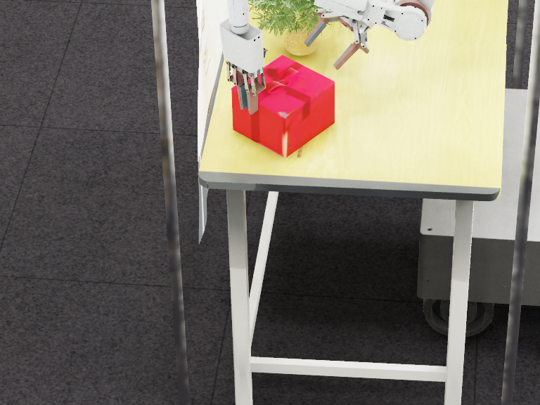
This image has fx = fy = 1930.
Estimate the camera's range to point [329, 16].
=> 13.1 feet
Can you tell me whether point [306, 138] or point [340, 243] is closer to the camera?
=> point [306, 138]
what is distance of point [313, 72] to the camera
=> 13.0 feet
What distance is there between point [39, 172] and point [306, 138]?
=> 4.3 feet
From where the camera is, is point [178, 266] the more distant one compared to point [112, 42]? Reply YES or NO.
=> NO
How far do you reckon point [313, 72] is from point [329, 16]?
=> 0.4 feet
